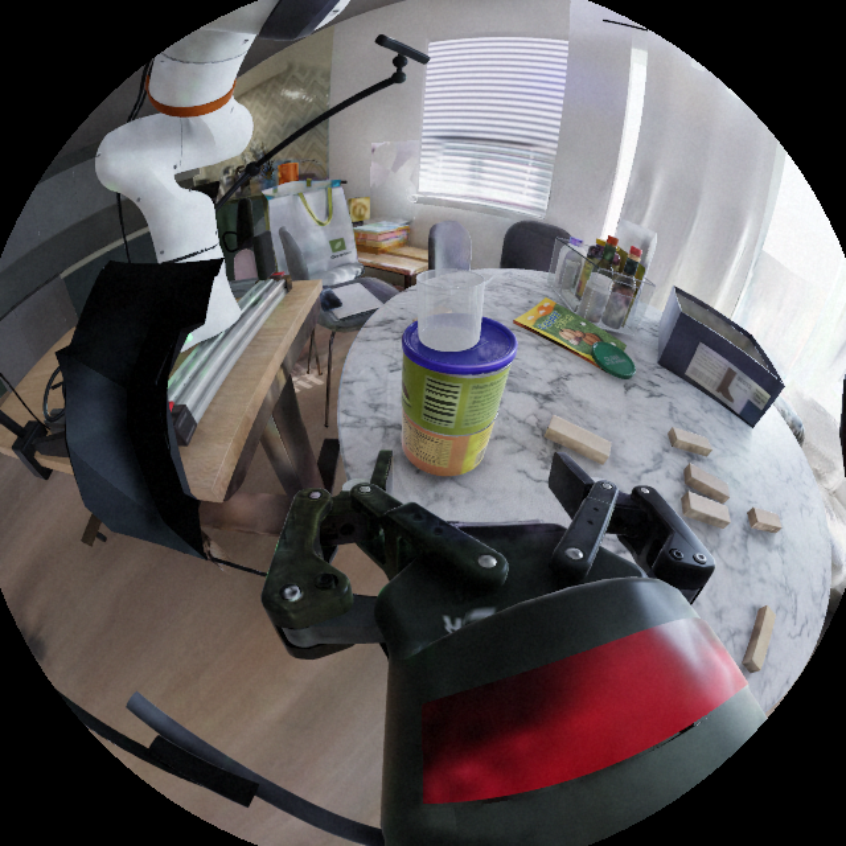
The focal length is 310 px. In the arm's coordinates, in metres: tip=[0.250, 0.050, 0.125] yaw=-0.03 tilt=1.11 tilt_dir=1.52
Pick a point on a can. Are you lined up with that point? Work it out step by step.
Can: pixel (481, 393)
Spot straight below the gripper: (449, 529)
Offset right in the image ≈ 0.013 m
Offset up in the image ≈ 0.054 m
Image right, in the arm's axes = (cos(yaw), sin(yaw)) = (cos(-0.03), sin(-0.03)) = (1.000, -0.030)
Image up, in the arm's axes = (-sin(yaw), cos(yaw)) = (0.030, 1.000)
Move = offset right · image right + offset up · image up = 0.013 · (1.000, -0.030) + 0.054 · (0.030, 1.000) = (0.015, 0.054) m
Goal = tip + move = (0.250, 0.050) + (0.015, 0.054) = (0.265, 0.104) m
Distance to move = √(0.015² + 0.054²) = 0.056 m
Lined up (within 0.02 m)? 0.056 ≥ 0.02, so no
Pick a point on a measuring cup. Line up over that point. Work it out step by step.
Measuring cup: pixel (455, 328)
Spot straight below the gripper: (449, 529)
Offset right in the image ≈ -0.009 m
Offset up in the image ≈ 0.070 m
Image right, in the arm's axes = (cos(yaw), sin(yaw)) = (cos(-0.03), sin(-0.03)) = (1.000, -0.030)
Image up, in the arm's axes = (-sin(yaw), cos(yaw)) = (0.030, 1.000)
Move = offset right · image right + offset up · image up = -0.009 · (1.000, -0.030) + 0.070 · (0.030, 1.000) = (-0.007, 0.070) m
Goal = tip + move = (0.250, 0.050) + (-0.007, 0.070) = (0.243, 0.120) m
Distance to move = √((-0.007)² + 0.070²) = 0.070 m
Lined up already (within 0.02 m)? 0.070 ≥ 0.02, so no
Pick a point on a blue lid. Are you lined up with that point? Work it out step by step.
Blue lid: pixel (493, 340)
Spot straight below the gripper: (449, 529)
Offset right in the image ≈ 0.024 m
Offset up in the image ≈ 0.092 m
Image right, in the arm's axes = (cos(yaw), sin(yaw)) = (cos(-0.03), sin(-0.03)) = (1.000, -0.030)
Image up, in the arm's axes = (-sin(yaw), cos(yaw)) = (0.030, 1.000)
Move = offset right · image right + offset up · image up = 0.024 · (1.000, -0.030) + 0.092 · (0.030, 1.000) = (0.027, 0.091) m
Goal = tip + move = (0.250, 0.050) + (0.027, 0.091) = (0.277, 0.141) m
Distance to move = √(0.027² + 0.091²) = 0.095 m
Lined up (within 0.02 m)? 0.095 ≥ 0.02, so no
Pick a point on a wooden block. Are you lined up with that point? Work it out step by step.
Wooden block: pixel (714, 509)
Spot straight below the gripper: (449, 529)
Offset right in the image ≈ 0.312 m
Offset up in the image ≈ -0.015 m (measured in the arm's xy plane; from this camera angle, the point appears above the landing spot)
Image right, in the arm's axes = (cos(yaw), sin(yaw)) = (cos(-0.03), sin(-0.03)) = (1.000, -0.030)
Image up, in the arm's axes = (-sin(yaw), cos(yaw)) = (0.030, 1.000)
Move = offset right · image right + offset up · image up = 0.312 · (1.000, -0.030) + (-0.015) · (0.030, 1.000) = (0.312, -0.024) m
Goal = tip + move = (0.250, 0.050) + (0.312, -0.024) = (0.562, 0.026) m
Distance to move = √(0.312² + (-0.024)²) = 0.313 m
Lined up (within 0.02 m)? 0.313 ≥ 0.02, so no
